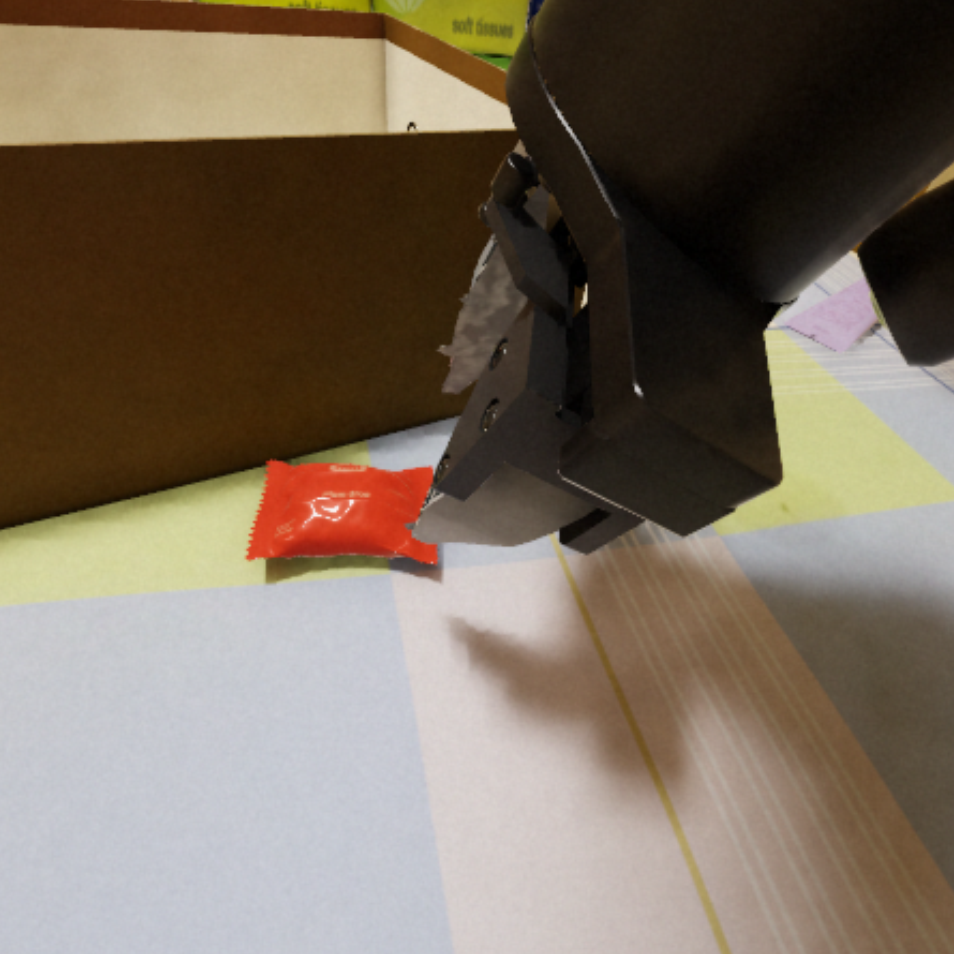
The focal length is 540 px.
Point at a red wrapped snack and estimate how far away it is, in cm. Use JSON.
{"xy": [350, 517], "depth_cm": 19.8}
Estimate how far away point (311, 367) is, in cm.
21.8
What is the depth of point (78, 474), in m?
0.204
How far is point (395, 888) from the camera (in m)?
0.145
